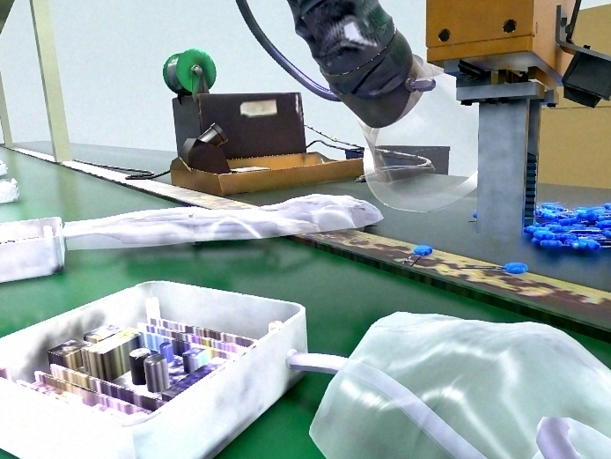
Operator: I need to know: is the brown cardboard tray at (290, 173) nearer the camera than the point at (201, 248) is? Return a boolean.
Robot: false
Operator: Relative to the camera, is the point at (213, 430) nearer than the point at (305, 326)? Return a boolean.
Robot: true
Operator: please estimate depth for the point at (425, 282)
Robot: 11.9 in
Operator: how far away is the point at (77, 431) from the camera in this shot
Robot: 5.4 in
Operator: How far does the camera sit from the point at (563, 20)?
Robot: 9.8 in
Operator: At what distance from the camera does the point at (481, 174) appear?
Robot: 10.6 in
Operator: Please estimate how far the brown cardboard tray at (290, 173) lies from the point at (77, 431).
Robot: 23.0 in
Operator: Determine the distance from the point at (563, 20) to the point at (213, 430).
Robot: 9.7 in
